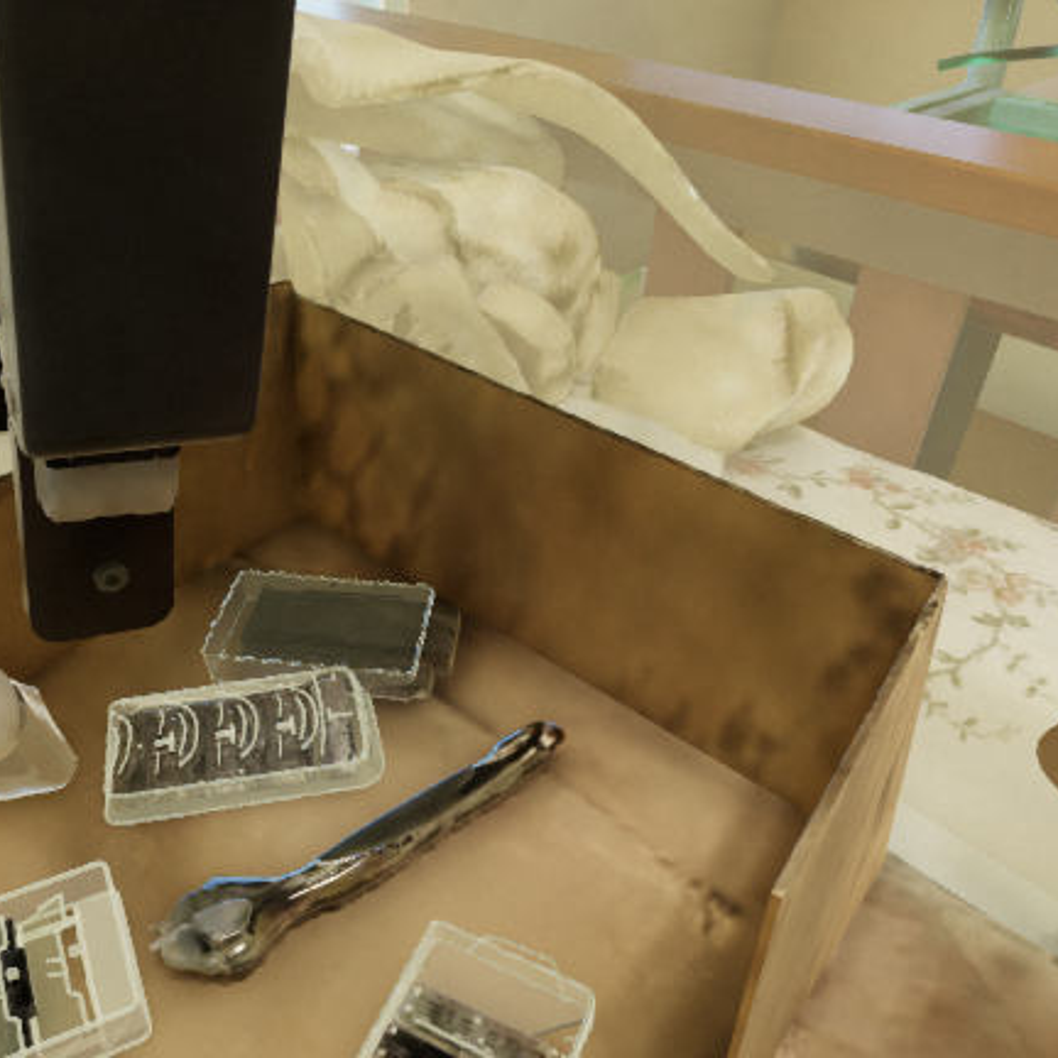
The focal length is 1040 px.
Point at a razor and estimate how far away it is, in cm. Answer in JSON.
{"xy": [214, 934], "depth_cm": 26.1}
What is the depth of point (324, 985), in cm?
26.7
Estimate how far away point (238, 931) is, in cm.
26.2
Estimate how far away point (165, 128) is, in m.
0.099
